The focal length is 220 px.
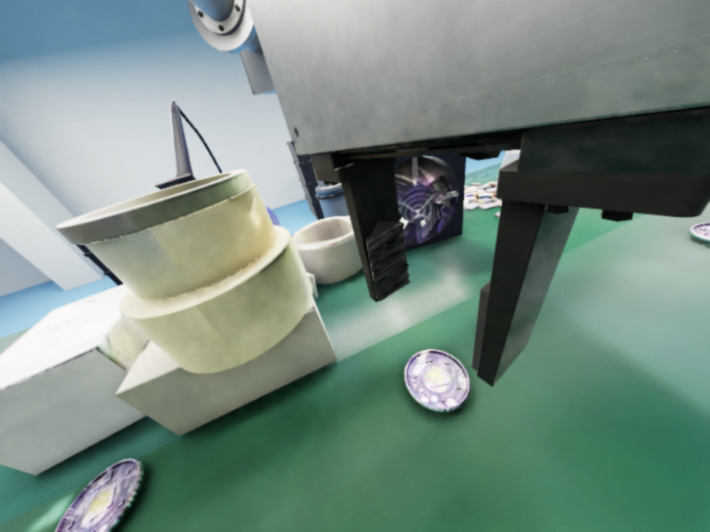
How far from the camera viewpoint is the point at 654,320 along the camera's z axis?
161mm

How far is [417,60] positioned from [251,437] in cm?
21.7

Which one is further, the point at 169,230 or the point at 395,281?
the point at 395,281

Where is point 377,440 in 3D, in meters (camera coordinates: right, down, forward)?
(0.014, 0.110, 0.138)

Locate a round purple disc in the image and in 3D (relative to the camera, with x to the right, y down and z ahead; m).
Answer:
[435,392], at (0.055, 0.086, 0.148)

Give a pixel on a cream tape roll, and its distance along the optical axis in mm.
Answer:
(200, 199), 105 mm

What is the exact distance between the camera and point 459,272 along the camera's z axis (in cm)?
25.2

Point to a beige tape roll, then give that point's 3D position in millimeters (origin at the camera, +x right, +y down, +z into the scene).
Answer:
(234, 337), at (-67, 40, 121)

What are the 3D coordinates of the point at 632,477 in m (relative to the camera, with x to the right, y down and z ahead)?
(0.132, 0.101, 0.104)

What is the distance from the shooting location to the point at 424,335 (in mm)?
193

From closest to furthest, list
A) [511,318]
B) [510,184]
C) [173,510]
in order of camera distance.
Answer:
[510,184]
[511,318]
[173,510]

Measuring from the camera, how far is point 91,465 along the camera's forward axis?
164mm

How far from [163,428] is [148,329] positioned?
127 mm

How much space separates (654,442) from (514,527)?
8.6 cm

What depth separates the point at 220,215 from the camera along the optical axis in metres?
0.113

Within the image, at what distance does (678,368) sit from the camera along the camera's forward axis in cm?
13.5

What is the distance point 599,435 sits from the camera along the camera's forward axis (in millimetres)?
118

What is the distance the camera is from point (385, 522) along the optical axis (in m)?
0.110

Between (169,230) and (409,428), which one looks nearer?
(169,230)

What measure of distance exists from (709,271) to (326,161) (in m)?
0.327
